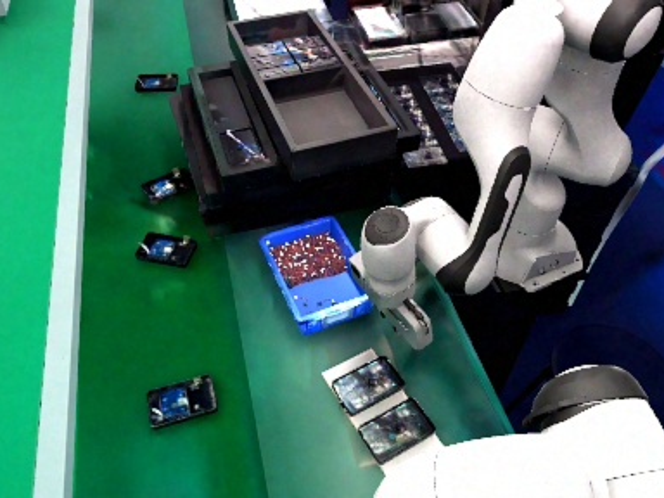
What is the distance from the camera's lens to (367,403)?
105.8 cm

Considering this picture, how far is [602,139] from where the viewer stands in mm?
957

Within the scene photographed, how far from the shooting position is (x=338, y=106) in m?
1.307

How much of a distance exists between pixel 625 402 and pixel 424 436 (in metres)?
0.554

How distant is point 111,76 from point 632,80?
1.503m

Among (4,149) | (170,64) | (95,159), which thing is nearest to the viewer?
(4,149)

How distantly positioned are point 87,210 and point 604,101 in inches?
45.82

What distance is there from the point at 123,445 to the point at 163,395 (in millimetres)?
108

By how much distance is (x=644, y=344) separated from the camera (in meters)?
1.493

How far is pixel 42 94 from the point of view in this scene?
0.878m

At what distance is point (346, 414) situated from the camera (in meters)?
1.060

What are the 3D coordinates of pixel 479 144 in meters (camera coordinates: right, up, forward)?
(0.203, 0.143, 0.786)

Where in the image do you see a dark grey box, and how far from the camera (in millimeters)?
[308, 104], 1310 millimeters

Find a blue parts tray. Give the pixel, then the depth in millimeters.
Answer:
(319,319), 1126 millimeters

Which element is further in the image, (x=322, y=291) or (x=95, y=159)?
(x=95, y=159)

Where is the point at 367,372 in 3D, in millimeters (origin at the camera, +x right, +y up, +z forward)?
(68, -236, 1098)

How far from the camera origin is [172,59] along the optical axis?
188.3cm

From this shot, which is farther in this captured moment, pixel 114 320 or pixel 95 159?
pixel 95 159

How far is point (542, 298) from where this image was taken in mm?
1319
